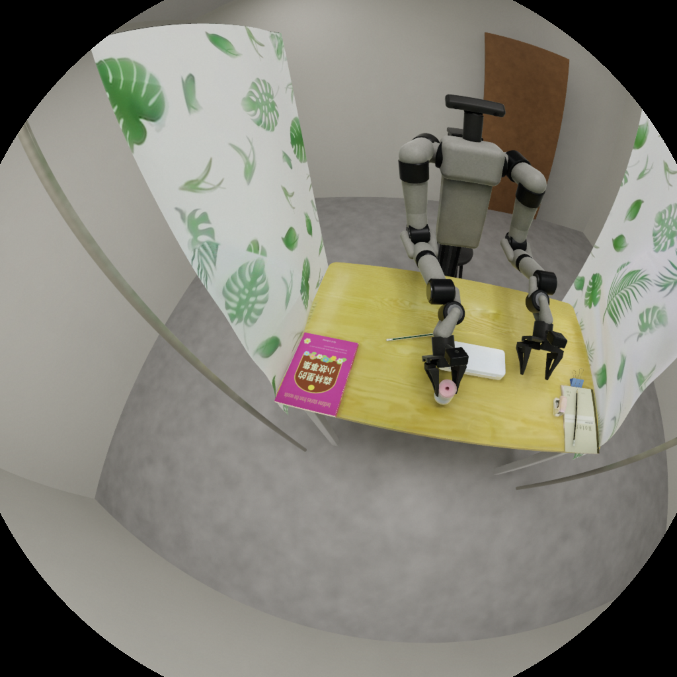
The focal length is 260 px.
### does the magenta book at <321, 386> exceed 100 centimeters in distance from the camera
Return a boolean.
false

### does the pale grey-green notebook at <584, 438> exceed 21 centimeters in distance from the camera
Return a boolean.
true

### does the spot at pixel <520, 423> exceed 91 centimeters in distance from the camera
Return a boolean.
false

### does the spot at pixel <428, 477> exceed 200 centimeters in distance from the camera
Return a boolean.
false

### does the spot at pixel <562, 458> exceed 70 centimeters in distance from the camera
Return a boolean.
true

